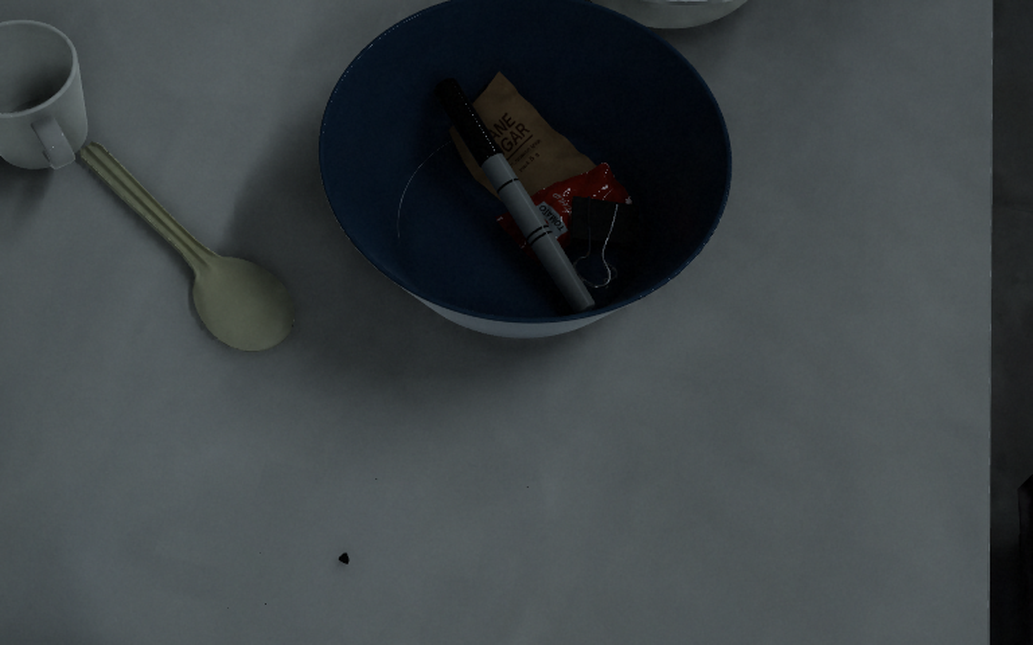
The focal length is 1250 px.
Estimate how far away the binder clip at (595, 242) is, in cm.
58.8
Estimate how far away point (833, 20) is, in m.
0.661
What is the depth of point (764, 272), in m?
0.580
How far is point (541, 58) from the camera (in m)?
0.591
